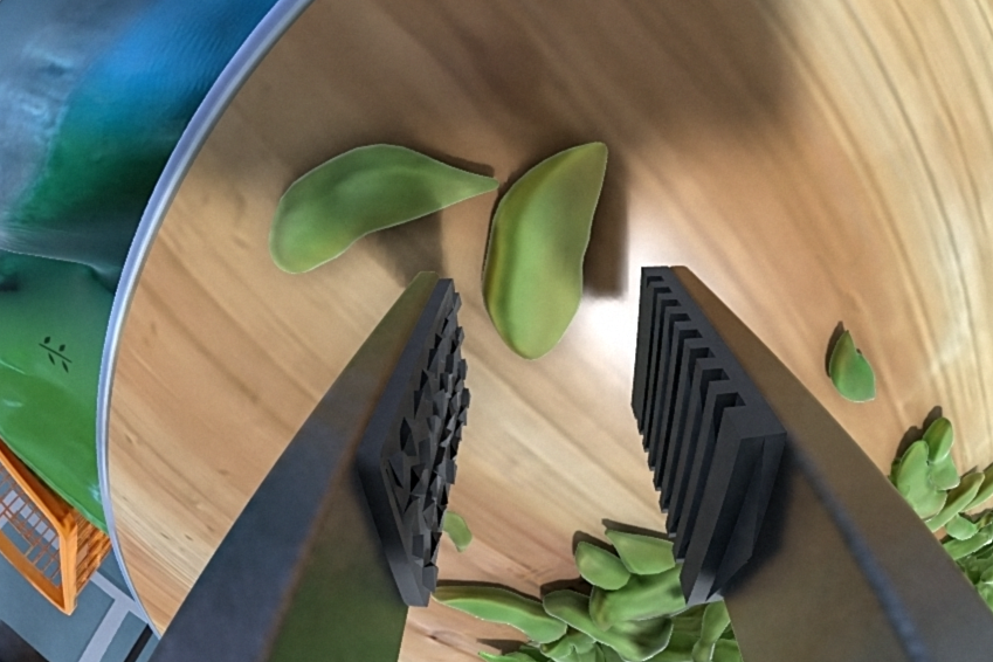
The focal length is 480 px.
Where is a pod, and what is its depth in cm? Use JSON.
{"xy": [559, 192], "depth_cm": 7.7}
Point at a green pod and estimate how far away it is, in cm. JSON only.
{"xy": [622, 633], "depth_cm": 11.2}
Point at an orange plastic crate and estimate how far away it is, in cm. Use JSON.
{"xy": [81, 560], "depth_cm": 34.5}
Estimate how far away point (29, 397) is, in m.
0.239
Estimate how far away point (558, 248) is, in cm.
7.9
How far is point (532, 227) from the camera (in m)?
0.078
